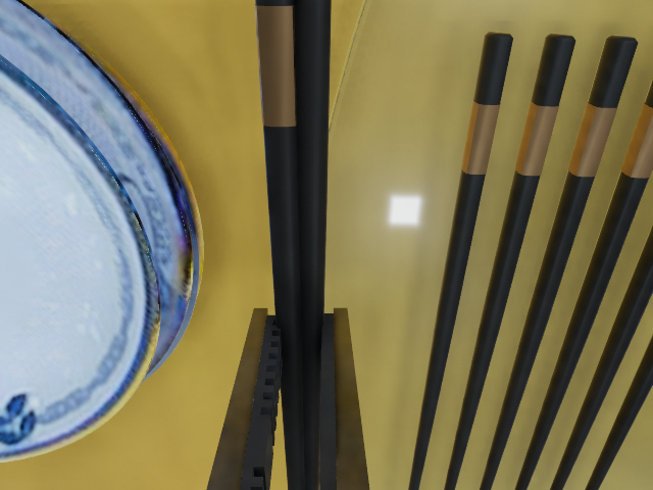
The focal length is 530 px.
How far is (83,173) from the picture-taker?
0.468ft

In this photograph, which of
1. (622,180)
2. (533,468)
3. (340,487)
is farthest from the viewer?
(533,468)

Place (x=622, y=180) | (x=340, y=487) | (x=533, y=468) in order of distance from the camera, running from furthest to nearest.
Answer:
1. (x=533, y=468)
2. (x=622, y=180)
3. (x=340, y=487)

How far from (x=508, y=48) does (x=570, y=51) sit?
0.056ft

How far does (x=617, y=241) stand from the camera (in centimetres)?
17.4

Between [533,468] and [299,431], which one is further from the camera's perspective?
[533,468]

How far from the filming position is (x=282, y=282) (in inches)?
4.76

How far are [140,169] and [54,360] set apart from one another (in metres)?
0.082

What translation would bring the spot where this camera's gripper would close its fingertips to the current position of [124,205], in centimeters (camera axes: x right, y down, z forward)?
(-4.9, -3.3, 0.6)

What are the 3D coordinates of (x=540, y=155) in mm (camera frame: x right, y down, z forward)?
(64, -27, 158)

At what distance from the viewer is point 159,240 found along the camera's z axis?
0.166 meters

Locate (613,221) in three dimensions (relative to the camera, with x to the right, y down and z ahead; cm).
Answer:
(9.3, -0.8, 17.1)

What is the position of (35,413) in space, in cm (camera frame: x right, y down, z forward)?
(-10.6, 6.2, 19.2)

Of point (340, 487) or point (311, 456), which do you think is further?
point (311, 456)

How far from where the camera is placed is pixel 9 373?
0.622 ft

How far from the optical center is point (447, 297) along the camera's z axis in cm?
18.6

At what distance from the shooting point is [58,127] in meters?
0.134

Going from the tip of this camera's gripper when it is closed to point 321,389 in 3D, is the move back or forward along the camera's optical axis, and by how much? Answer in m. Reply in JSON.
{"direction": "back", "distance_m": 0.026}

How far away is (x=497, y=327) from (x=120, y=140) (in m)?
0.142

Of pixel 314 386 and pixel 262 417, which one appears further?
pixel 314 386

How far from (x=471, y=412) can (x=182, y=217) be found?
0.466ft

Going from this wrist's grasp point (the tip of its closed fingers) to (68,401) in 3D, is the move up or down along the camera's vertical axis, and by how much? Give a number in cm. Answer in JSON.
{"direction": "down", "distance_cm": 3.4}

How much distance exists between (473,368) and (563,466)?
7.9 cm

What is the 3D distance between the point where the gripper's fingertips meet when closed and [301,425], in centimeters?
3.0

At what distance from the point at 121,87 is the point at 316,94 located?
8.4 cm

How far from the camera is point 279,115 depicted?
101 millimetres

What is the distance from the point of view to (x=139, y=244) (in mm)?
151
